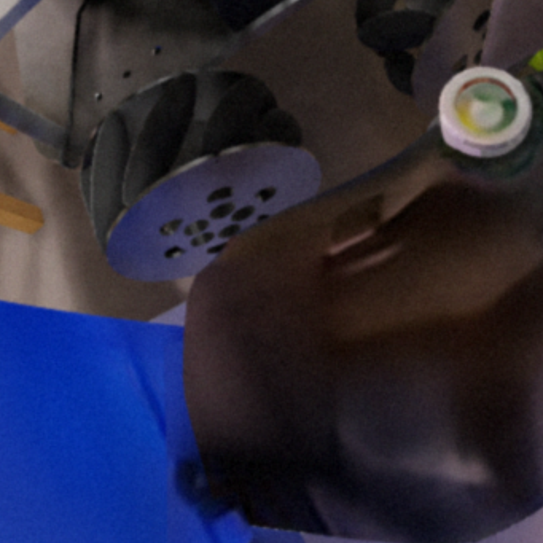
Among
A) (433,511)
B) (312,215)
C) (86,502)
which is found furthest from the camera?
(312,215)

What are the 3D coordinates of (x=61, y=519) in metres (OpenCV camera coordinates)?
(-0.088, 0.116, 0.168)

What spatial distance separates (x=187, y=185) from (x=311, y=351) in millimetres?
124

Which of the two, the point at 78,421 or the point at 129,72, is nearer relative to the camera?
the point at 78,421

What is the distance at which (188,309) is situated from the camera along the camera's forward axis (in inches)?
10.18

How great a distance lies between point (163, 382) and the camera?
0.303m

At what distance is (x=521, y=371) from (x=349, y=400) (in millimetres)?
91

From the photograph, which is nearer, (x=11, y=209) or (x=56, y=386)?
(x=56, y=386)

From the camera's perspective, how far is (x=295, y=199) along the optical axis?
36.0cm

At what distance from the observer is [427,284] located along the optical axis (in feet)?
0.704

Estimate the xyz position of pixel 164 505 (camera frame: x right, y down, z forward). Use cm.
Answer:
(-5.6, 13.9, 23.5)

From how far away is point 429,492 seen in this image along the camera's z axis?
21.4cm

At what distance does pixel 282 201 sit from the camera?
35.2 centimetres

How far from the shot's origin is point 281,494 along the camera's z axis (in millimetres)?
230

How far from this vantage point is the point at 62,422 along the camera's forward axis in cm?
20.1

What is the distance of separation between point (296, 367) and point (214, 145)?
0.134 m

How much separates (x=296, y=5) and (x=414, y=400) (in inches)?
10.66

